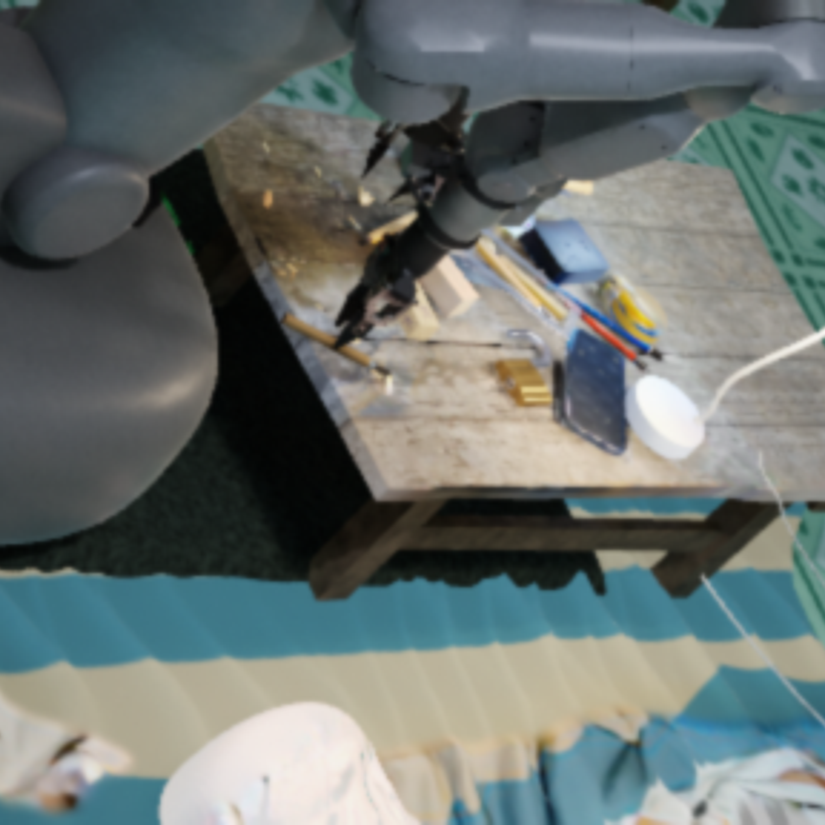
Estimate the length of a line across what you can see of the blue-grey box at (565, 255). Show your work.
Actual span ~ 9.0 cm
Opposite edges: (540, 220), (585, 283)
Span in pixels = sqrt((585 - 540)**2 + (283 - 220)**2) = 77 px
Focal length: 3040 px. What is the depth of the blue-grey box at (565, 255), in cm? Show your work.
Distance from the camera = focal length * actual span / span in pixels = 3040 * 9.0 / 77 = 355.3 cm
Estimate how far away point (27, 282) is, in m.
2.921
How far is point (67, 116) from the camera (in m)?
2.820
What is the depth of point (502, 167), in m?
2.949
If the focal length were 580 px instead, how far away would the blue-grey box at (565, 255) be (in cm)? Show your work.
Distance from the camera = focal length * actual span / span in pixels = 580 * 9.0 / 77 = 67.8 cm
